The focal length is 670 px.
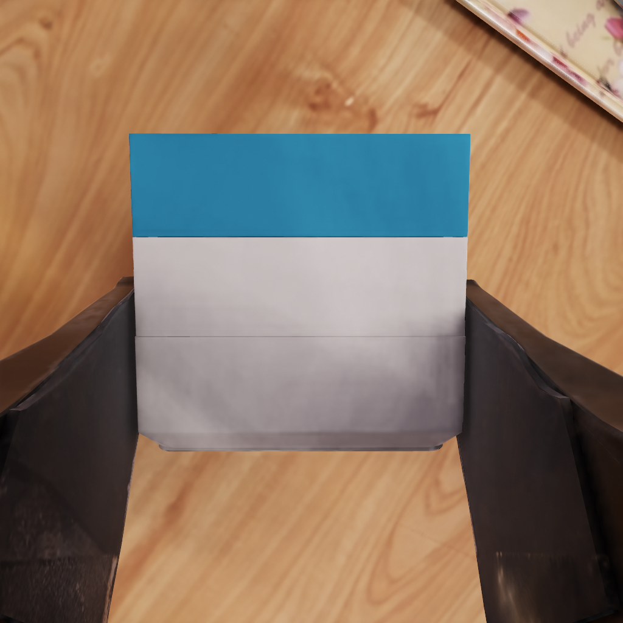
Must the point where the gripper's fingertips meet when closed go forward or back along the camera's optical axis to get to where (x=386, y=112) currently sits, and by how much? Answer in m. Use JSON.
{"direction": "forward", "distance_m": 0.090}

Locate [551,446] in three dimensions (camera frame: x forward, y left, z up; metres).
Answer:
(0.090, -0.032, -0.018)

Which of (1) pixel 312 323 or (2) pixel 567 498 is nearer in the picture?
(2) pixel 567 498

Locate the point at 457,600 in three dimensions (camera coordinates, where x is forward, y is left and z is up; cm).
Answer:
(26.3, -5.7, -11.3)

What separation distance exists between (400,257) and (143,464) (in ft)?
0.520

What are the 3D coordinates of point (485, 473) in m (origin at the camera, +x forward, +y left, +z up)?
(0.121, -0.031, -0.029)

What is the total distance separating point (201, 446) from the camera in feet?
0.442

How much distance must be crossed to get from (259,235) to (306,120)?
118mm

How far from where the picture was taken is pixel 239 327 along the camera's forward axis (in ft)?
0.424

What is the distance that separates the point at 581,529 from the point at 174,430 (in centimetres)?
7.8

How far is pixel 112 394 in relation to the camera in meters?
0.120

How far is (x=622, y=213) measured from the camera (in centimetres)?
24.3

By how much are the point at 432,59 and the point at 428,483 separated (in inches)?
6.07

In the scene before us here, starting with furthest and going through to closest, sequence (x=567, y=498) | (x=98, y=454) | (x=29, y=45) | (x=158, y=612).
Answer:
(x=158, y=612), (x=29, y=45), (x=98, y=454), (x=567, y=498)

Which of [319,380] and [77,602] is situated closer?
[77,602]

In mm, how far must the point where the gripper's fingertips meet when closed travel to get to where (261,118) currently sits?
107

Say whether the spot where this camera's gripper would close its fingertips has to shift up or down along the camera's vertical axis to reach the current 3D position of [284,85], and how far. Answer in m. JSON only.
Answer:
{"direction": "up", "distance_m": 0.070}

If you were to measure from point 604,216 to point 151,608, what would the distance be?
224 millimetres

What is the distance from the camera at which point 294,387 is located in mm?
131

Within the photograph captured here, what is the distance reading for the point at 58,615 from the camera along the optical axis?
0.097 metres

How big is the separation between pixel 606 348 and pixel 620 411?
184mm

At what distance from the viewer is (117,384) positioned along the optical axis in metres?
0.122

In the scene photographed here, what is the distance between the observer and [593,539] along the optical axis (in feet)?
0.258

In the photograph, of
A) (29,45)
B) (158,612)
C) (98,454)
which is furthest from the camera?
(158,612)

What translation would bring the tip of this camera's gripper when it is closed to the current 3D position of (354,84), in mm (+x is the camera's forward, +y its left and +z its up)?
(88, -17, 70)

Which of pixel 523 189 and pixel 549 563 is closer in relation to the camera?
pixel 549 563

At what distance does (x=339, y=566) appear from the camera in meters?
0.258
